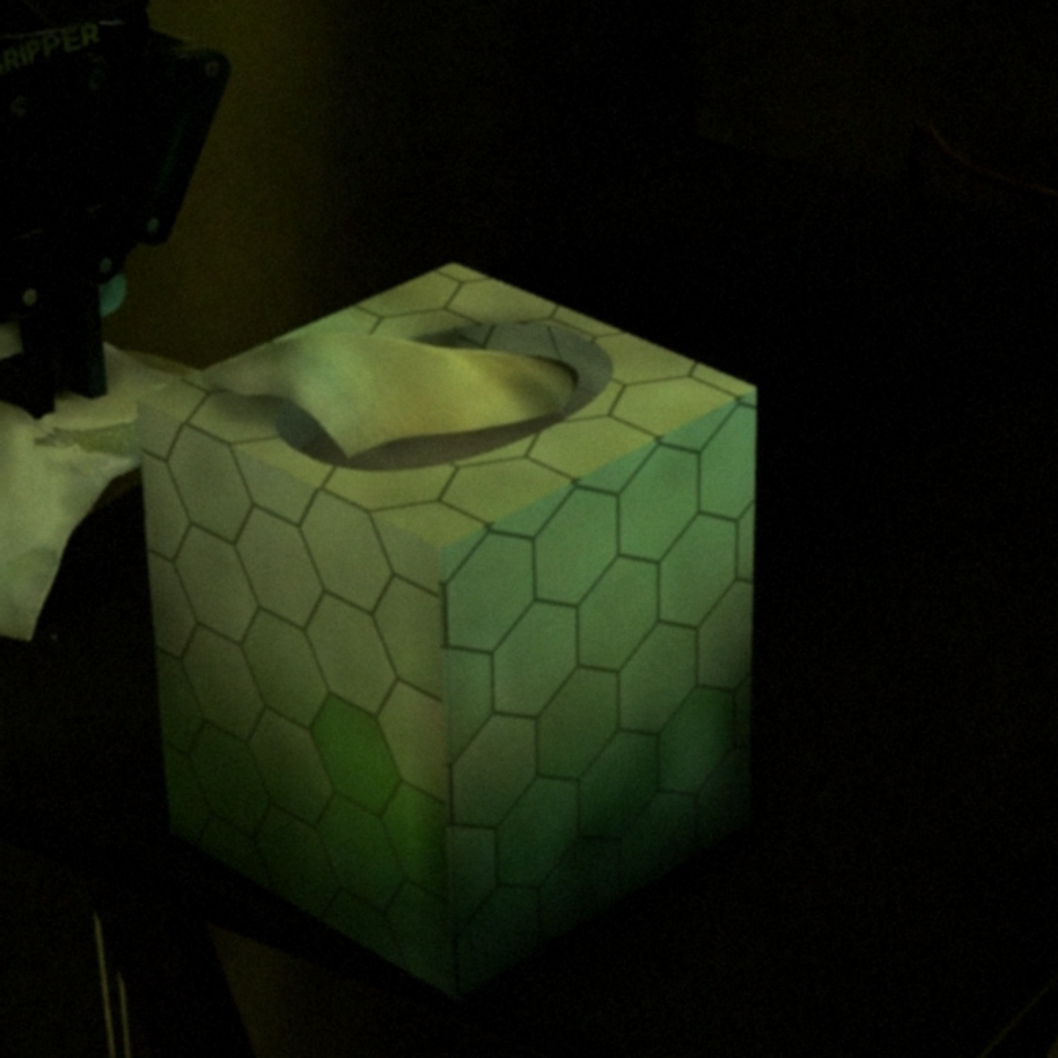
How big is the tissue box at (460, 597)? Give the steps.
Real size: about 18.7 cm
Edges: (436, 270), (489, 980)
Size in the image = sqrt((489 - 436)^2 + (980 - 270)^2) = 712 px
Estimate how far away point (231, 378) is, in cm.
91.5
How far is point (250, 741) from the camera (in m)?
0.93
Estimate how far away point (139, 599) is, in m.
1.08
